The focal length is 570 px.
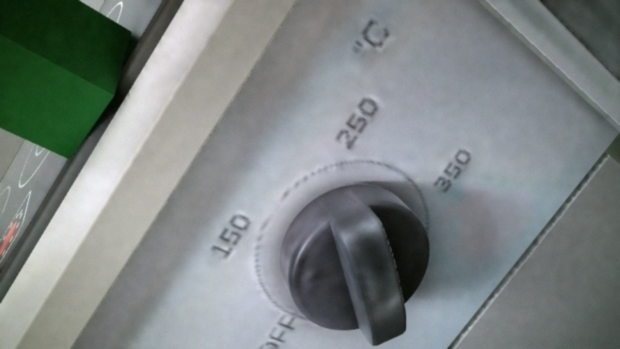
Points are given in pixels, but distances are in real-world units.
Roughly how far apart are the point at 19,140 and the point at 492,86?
0.32 m

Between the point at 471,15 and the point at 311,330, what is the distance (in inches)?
3.91

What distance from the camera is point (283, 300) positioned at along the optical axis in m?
0.16

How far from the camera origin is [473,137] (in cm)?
16.0

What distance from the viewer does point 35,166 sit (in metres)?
0.23

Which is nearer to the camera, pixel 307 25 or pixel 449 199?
pixel 307 25

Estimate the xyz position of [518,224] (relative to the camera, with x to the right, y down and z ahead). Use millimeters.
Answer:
(66, 16, 180)

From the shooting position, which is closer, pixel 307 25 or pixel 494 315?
pixel 307 25

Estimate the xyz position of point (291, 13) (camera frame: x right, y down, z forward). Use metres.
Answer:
(-0.004, -0.037, 0.129)

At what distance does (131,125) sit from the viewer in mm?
133

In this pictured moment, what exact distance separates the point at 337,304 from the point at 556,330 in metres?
0.10

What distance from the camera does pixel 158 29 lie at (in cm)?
15.2

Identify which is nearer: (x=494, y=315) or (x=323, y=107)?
(x=323, y=107)

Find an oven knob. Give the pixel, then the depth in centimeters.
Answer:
(367, 233), 13.4 centimeters

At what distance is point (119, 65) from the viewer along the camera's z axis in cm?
16.1

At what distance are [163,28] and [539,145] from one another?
0.11m

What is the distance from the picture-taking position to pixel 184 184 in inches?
5.43

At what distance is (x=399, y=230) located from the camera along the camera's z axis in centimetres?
14.8
